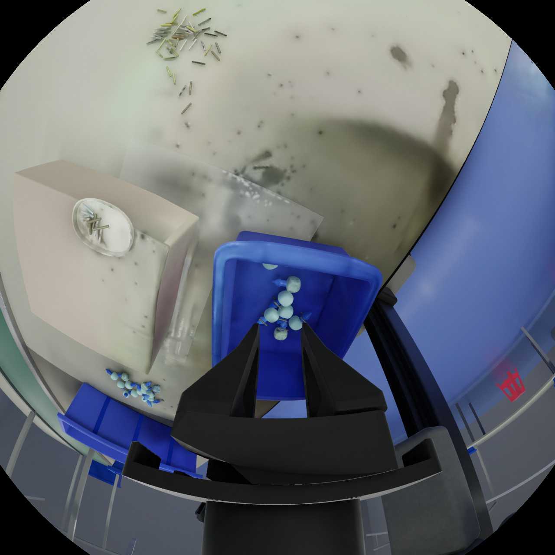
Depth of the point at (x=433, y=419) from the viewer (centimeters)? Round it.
38 centimetres
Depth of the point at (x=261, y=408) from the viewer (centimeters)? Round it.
31 centimetres
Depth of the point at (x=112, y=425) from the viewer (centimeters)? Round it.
28 centimetres
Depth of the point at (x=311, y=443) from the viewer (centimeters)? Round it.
6 centimetres
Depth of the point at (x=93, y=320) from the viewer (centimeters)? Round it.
14 centimetres
